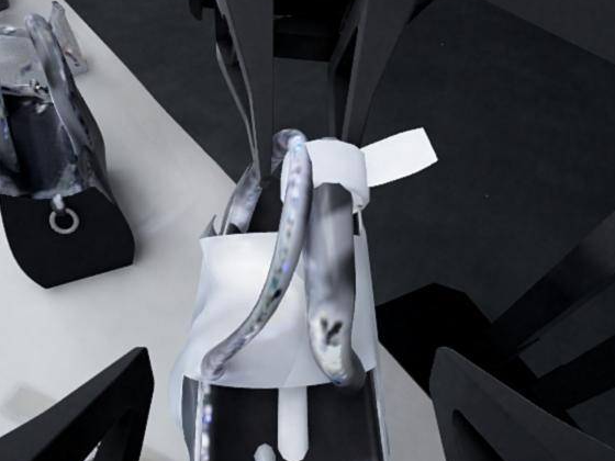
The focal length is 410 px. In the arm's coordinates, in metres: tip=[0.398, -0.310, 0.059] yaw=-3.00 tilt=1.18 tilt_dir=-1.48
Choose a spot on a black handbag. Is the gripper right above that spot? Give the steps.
Black handbag: pixel (57, 181)
Spot straight below the gripper: (264, 444)
Error right in the picture: about -0.197 m
Error up in the picture: about 0.245 m
Picture right, in the arm's axes = (cos(yaw), sin(yaw)) = (cos(-3.00), sin(-3.00)) = (-0.990, -0.141)
Picture up, in the arm's axes = (-sin(yaw), cos(yaw)) = (0.141, -0.990)
Move = error right * picture right + error up * picture up = -0.197 * (-0.990, -0.141) + 0.245 * (0.141, -0.990) = (0.230, -0.215) m
Target = tip + move = (0.398, -0.310) + (0.230, -0.215) = (0.628, -0.525) m
Length of the move = sqrt(0.230^2 + (-0.215)^2) = 0.315 m
Lined up (within 0.02 m)? 0.315 >= 0.02, so no
